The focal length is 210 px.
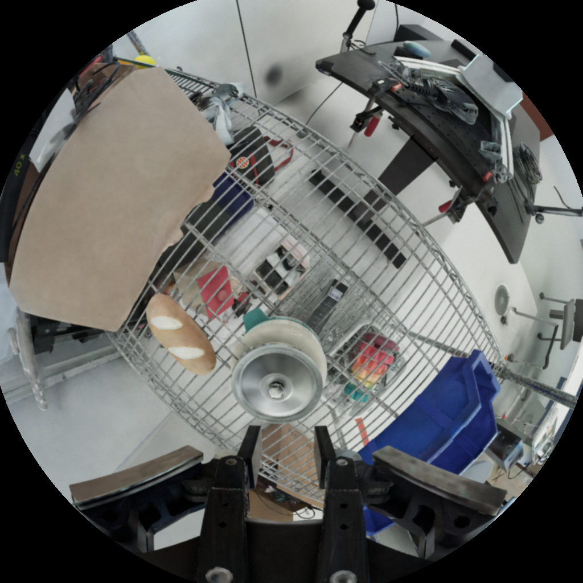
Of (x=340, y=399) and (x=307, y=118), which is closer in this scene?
(x=340, y=399)

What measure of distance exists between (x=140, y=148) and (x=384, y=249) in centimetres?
36.8

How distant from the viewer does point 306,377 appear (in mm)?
209

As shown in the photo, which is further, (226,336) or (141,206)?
(226,336)

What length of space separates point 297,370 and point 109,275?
0.306 metres

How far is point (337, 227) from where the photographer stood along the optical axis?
39.39 inches

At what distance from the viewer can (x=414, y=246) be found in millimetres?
1001

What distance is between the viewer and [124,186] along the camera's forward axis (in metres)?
0.192

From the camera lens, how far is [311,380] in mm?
209

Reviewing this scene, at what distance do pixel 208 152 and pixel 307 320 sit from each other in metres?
0.663

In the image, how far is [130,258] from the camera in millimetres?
257

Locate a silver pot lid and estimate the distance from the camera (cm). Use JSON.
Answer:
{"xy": [275, 380], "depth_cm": 20.7}

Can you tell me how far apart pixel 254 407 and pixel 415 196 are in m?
1.288

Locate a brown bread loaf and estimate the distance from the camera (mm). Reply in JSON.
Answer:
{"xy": [165, 320], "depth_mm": 245}

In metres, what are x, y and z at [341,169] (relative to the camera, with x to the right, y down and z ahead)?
(0.270, -0.661, 0.990)

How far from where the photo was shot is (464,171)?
254mm

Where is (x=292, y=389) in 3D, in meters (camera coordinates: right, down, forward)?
(0.001, 0.104, 0.207)

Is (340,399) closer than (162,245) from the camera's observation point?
No

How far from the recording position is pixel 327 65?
244 mm
